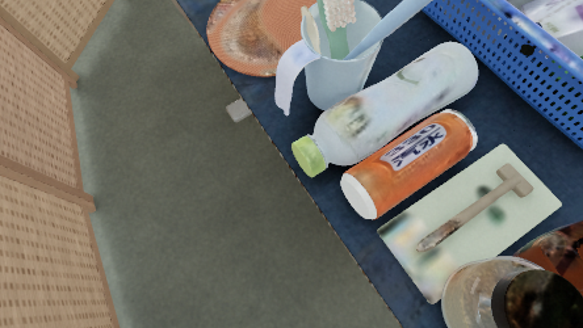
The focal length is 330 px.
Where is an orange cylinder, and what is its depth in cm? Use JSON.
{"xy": [390, 175], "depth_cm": 31.1}
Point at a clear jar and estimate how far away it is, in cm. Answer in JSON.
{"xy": [469, 307], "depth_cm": 26.4}
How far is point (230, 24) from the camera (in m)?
0.44
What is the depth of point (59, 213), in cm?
91.2
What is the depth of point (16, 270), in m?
0.68
